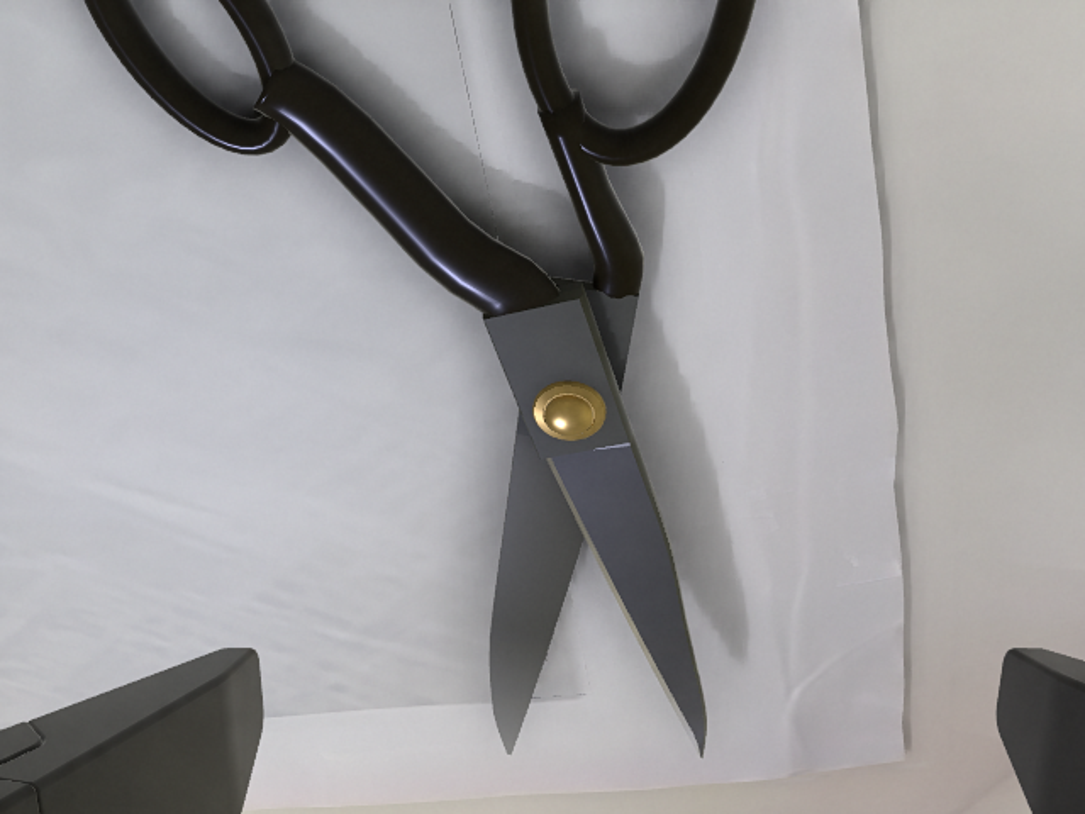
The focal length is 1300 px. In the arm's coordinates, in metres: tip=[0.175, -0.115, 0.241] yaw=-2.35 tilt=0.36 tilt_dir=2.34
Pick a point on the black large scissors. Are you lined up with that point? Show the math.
Black large scissors: at (612, 496)
Where the gripper would land: (597, 54)
Offset right in the image ≈ 0.006 m
Offset up in the image ≈ -0.112 m
Image right, in the arm's axes = (cos(yaw), sin(yaw)) = (cos(-2.35), sin(-2.35)) = (-0.703, -0.711)
Image up, in the arm's axes = (-sin(yaw), cos(yaw)) = (0.711, -0.703)
Move = offset right * image right + offset up * image up = 0.006 * (-0.703, -0.711) + (-0.112) * (0.711, -0.703) = (-0.084, 0.074) m
Target = tip + move = (0.175, -0.115) + (-0.084, 0.074) = (0.091, -0.041) m
Length of the move = sqrt((-0.084)^2 + 0.074^2) = 0.112 m
Lined up (within 0.02 m)? 0.112 >= 0.02, so no
